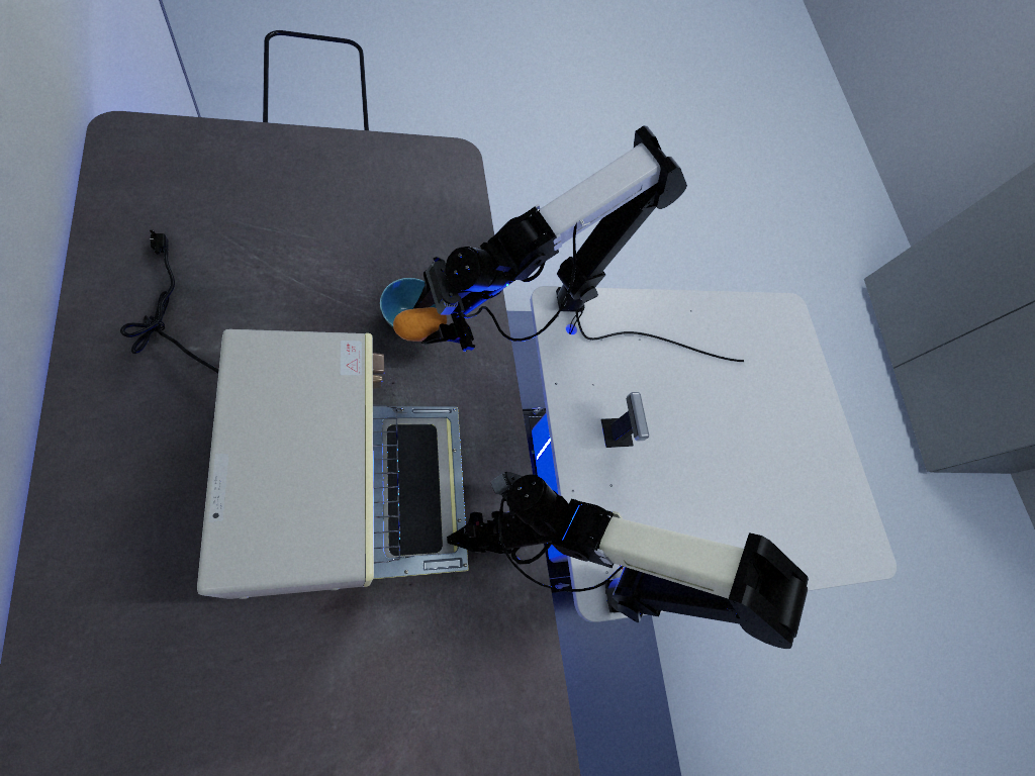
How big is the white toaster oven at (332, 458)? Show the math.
Real span ≈ 36.1 cm
Endpoints: (332, 332), (332, 589)
Span in the image = 589 - 332 = 257 px
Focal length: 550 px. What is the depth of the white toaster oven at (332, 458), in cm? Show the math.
Depth = focal length * real span / span in the image = 550 * 36.1 / 257 = 77.3 cm
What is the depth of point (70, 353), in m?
0.916
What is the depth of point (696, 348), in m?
1.245
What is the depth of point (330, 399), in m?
0.786
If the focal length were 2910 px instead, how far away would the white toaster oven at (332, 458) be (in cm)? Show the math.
Depth = focal length * real span / span in the image = 2910 * 36.1 / 257 = 408.8 cm
